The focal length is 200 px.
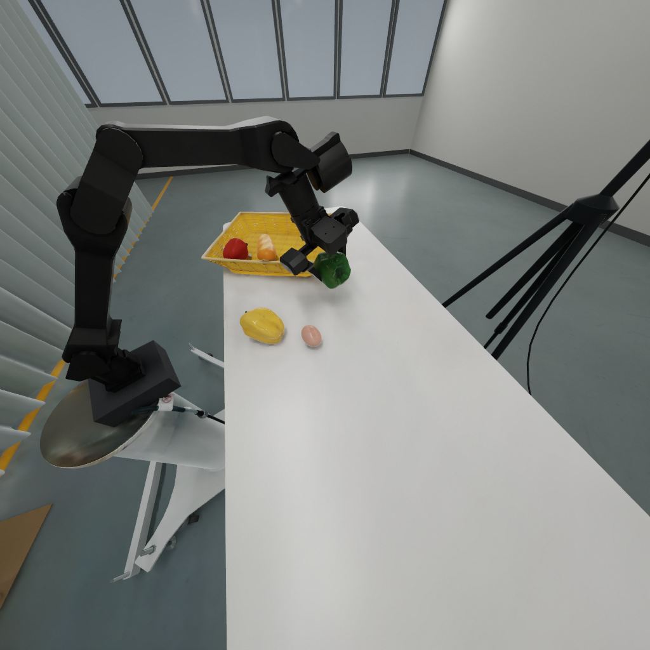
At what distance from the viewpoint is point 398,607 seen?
24.6 cm

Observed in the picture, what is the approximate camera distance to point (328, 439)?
14.21 inches

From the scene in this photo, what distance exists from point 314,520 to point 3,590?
149.6 centimetres

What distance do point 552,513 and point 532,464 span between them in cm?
6.1

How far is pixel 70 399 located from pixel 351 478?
0.675m

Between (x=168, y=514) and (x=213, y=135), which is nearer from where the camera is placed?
(x=213, y=135)

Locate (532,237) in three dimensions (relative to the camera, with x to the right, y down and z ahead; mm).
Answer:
(612, -258, 586)

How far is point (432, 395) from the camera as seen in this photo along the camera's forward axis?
0.409 meters

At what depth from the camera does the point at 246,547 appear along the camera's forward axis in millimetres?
278

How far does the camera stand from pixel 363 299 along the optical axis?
0.590 metres

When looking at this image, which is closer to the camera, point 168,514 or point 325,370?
point 325,370

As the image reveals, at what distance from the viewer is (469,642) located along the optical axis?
23.0 centimetres

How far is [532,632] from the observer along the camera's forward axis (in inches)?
9.21

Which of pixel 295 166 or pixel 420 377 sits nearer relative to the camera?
pixel 295 166

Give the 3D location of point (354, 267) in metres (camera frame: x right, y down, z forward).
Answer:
(0.103, -0.199, 0.690)

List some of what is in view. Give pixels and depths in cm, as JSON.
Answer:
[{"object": "green pepper", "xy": [334, 275], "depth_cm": 45.9}, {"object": "yellow pepper", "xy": [269, 328], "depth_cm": 45.3}]

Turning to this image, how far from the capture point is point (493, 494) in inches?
12.25

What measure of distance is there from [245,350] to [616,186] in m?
0.930
